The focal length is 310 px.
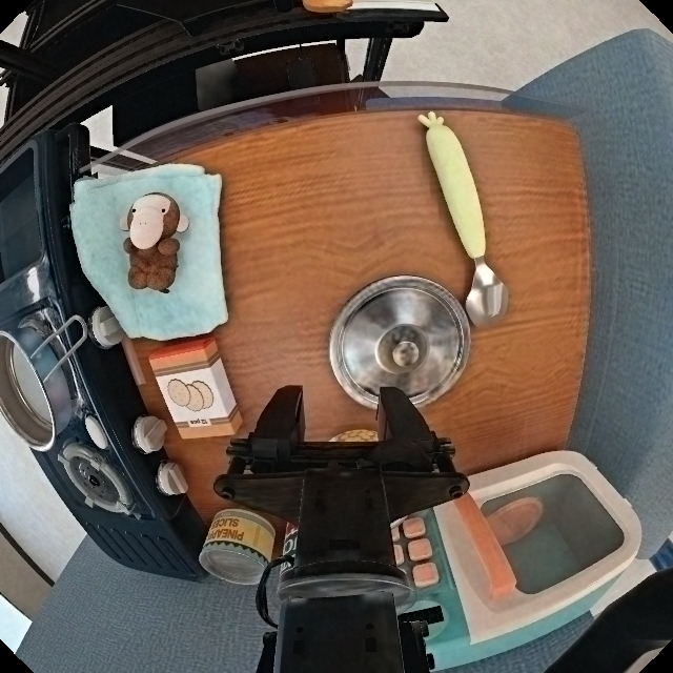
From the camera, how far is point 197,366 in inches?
7.70

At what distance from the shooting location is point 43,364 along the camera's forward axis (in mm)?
143

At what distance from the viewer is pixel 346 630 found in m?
0.05

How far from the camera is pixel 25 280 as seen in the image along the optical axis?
0.494ft

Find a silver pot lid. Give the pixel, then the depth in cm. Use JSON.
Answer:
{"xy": [405, 345], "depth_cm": 19.7}

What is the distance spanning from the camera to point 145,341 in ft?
0.69

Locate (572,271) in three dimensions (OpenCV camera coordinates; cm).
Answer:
(18.7, -5.1, 19.4)

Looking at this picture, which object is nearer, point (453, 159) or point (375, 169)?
point (453, 159)

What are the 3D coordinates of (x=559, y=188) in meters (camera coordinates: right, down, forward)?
(0.169, -0.112, 0.174)

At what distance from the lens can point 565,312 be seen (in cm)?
20.4

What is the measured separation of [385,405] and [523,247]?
15.3 cm

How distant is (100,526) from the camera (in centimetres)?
23.1

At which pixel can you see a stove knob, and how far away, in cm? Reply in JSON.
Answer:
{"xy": [150, 428], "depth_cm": 21.4}

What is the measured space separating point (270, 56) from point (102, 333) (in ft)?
2.54

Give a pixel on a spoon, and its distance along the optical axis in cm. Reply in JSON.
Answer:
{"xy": [482, 296], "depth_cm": 18.8}

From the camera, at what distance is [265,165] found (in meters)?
0.17

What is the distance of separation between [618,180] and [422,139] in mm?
215

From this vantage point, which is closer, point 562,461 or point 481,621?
point 481,621

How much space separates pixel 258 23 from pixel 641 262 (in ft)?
1.25
